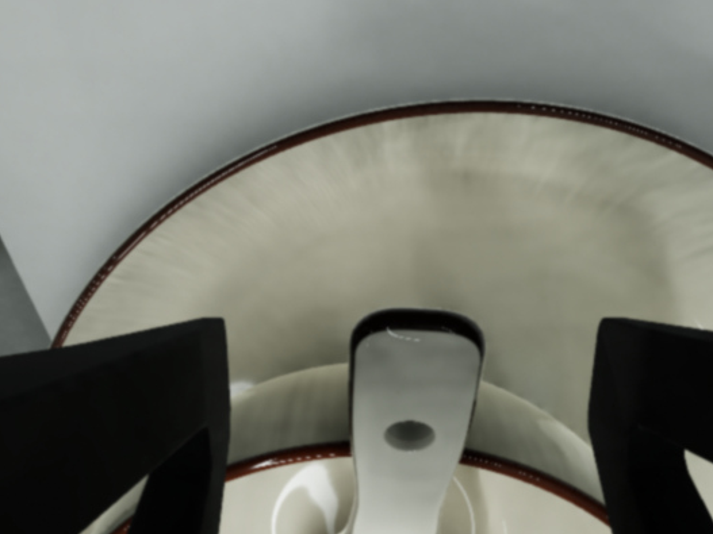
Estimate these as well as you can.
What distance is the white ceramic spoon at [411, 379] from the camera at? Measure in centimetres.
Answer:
10.7
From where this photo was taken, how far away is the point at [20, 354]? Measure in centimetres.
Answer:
6.2
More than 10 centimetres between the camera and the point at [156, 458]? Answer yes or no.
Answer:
no
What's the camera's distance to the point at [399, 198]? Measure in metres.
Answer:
0.176
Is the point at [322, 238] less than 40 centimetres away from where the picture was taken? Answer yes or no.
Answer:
yes
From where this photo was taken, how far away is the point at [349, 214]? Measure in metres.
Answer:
0.178
